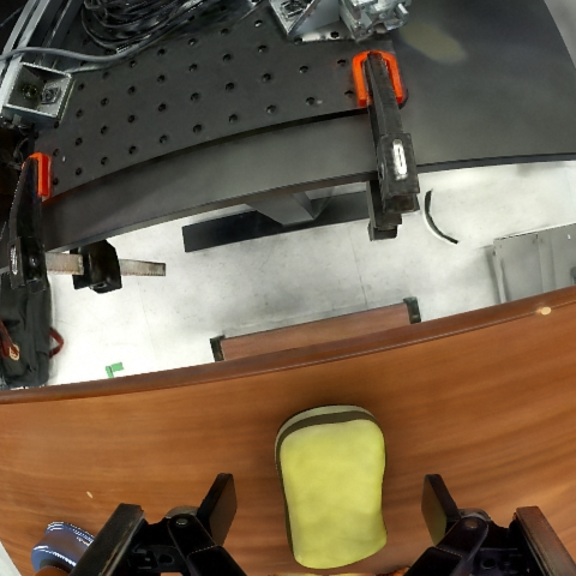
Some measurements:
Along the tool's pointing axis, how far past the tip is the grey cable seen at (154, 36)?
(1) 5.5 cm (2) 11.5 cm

(1)

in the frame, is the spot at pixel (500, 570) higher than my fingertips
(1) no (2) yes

(1)

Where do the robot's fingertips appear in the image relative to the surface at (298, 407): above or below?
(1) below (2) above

(1)

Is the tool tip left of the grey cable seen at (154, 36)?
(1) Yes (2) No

(2)

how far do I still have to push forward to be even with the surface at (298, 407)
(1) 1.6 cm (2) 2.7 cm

(2)

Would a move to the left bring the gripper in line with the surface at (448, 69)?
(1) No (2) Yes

(1)

